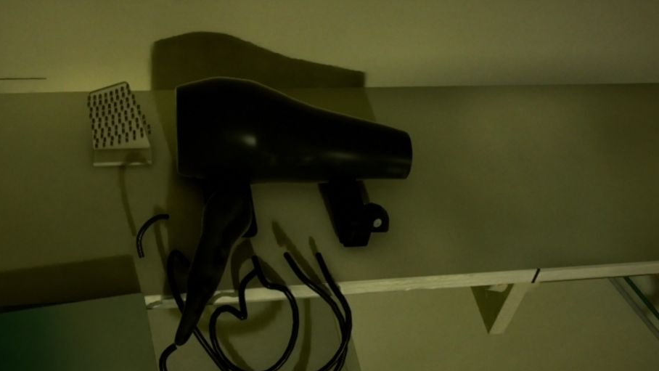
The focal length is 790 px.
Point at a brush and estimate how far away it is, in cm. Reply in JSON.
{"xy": [117, 110], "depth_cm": 75.0}
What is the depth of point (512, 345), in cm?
135.1
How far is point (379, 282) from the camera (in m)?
0.711
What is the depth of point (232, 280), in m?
0.692
